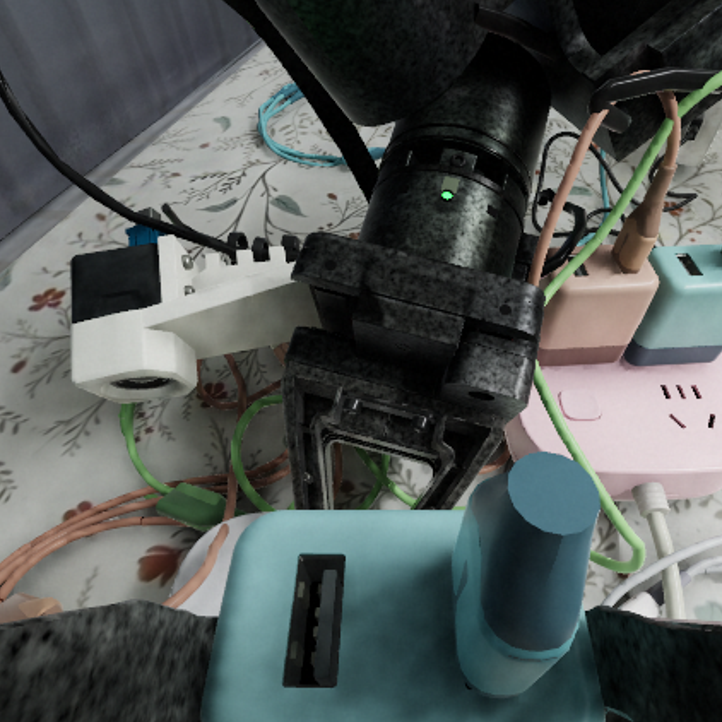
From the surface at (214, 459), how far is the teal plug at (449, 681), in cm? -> Somewhere around 19.5cm.
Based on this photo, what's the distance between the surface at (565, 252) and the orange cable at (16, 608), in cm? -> Around 20.6cm.
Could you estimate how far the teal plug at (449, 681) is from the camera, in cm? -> 4.9cm from the camera.
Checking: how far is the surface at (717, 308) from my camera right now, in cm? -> It's about 18.5cm away.
